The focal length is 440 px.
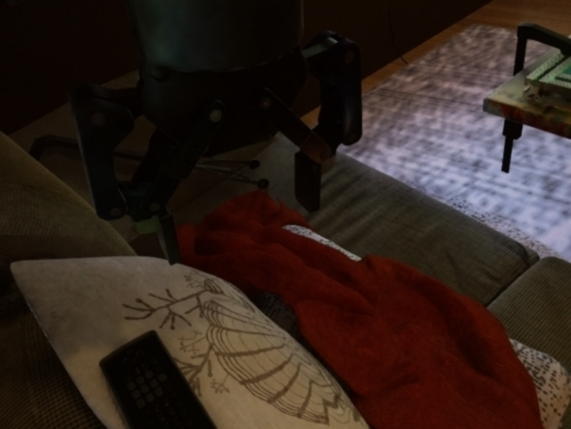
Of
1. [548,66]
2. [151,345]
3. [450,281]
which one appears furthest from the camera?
[450,281]

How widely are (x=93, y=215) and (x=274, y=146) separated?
2.131 ft

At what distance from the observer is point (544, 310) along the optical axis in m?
0.77

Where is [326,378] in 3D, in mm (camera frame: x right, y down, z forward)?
(46, 187, 502)

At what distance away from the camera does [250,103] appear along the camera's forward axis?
21.4 centimetres

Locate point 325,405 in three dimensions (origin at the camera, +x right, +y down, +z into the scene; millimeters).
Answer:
(39, 188, 436)

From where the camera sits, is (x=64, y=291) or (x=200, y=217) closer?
(x=64, y=291)

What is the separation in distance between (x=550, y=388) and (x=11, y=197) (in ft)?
2.63

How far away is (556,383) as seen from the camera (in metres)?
0.59

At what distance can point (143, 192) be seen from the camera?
0.732 feet

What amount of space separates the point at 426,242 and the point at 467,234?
8.8 cm

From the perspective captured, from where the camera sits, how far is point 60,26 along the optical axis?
156.9 centimetres

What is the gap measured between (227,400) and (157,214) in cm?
21.3

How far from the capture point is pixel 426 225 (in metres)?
0.99

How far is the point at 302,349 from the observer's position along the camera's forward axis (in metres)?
0.54

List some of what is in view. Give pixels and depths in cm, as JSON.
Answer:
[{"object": "black remote", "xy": [161, 386], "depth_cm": 35.4}, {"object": "long thin dark pole", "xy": [253, 164], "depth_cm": 131.5}]

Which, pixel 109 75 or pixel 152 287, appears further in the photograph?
pixel 109 75

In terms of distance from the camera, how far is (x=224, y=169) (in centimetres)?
121.8
